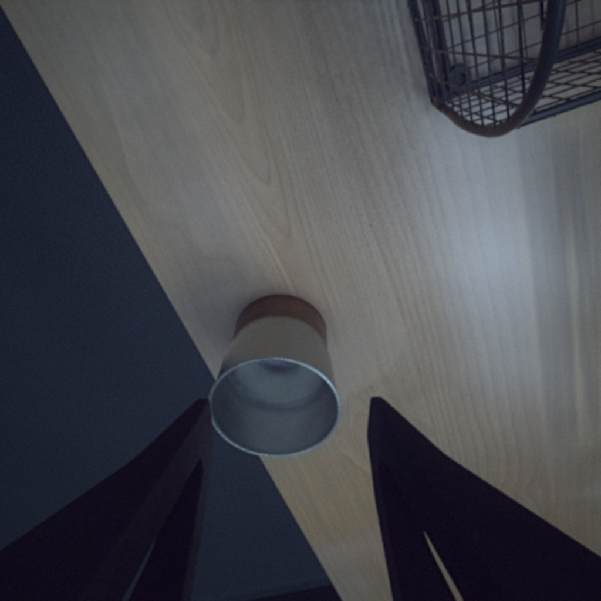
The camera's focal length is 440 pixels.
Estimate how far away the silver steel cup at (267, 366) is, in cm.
29.3
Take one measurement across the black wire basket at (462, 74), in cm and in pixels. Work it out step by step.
Physical size ~ 3.7 cm
Edges: (504, 4), (504, 134)
Apparent size = 134 - 4 = 130 px
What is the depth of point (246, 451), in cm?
27.5
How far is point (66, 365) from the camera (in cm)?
109.0
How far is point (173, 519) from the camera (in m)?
0.097
